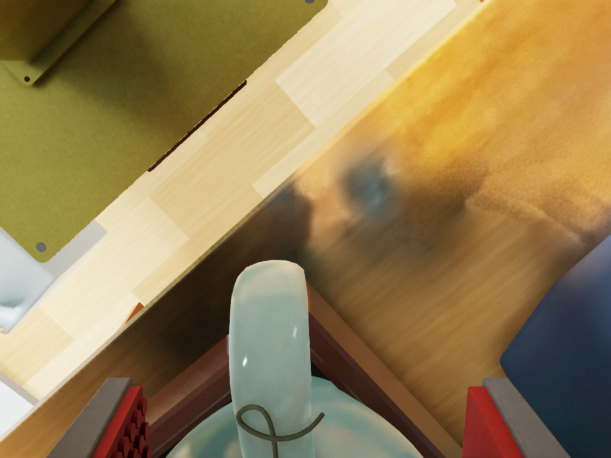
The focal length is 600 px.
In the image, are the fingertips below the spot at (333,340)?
yes
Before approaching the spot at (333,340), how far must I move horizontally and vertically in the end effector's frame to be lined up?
1.0 centimeters right, then 3.6 centimeters down
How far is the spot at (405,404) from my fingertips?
14.5 centimeters
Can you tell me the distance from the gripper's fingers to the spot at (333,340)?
11.4 centimeters
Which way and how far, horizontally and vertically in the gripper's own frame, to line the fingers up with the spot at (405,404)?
4.2 centimeters right, then 7.1 centimeters down
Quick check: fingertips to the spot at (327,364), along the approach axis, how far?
10.7 centimeters
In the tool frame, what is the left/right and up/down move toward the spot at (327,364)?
0.8 centimeters right, then 4.6 centimeters down
